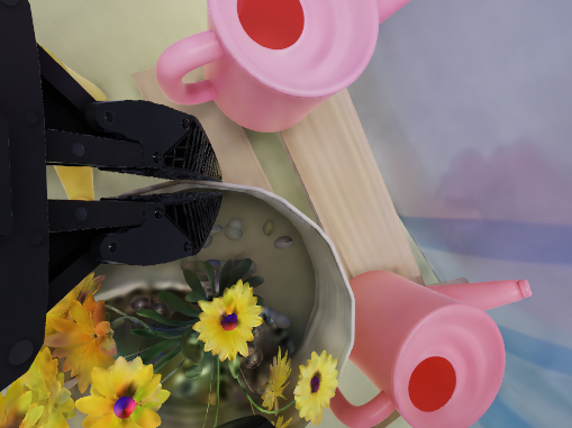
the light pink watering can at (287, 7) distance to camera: 26.7 centimeters
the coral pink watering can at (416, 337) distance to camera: 21.3 centimeters
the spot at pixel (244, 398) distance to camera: 24.6 centimeters
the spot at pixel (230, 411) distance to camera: 23.7 centimeters
